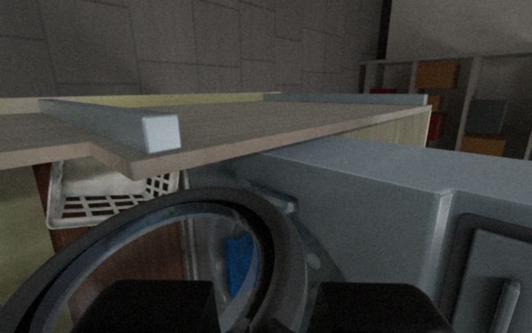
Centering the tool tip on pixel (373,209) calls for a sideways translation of 91mm right.
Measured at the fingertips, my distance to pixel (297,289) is 38mm.
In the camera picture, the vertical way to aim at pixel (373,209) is up.
